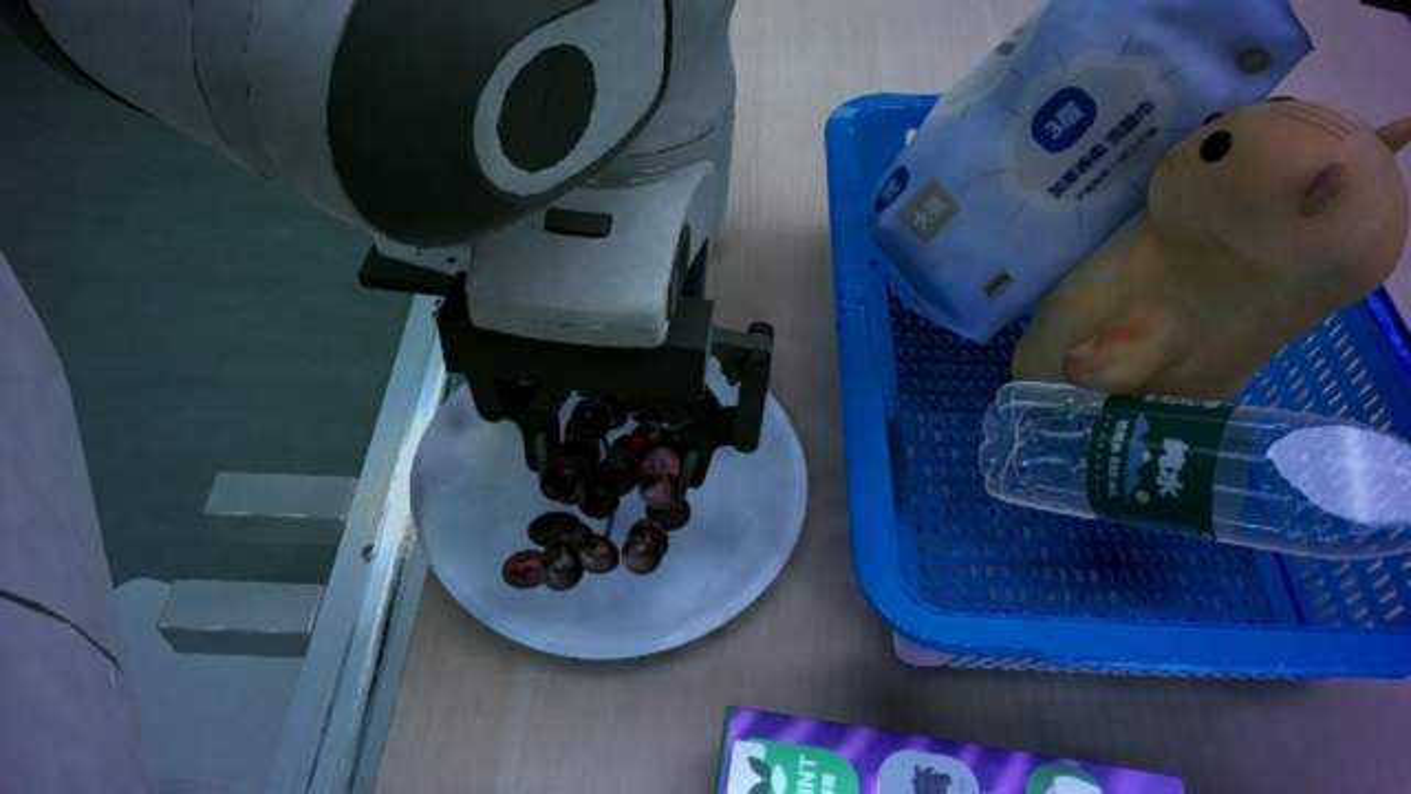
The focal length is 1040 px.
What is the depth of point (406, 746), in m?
0.467
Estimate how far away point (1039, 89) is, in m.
0.500
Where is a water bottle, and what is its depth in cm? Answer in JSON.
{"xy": [1048, 437], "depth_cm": 50.1}
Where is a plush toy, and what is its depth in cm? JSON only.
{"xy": [1151, 292], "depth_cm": 49.3}
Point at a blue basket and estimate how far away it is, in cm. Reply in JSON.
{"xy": [880, 534], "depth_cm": 42.0}
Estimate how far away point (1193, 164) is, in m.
0.460
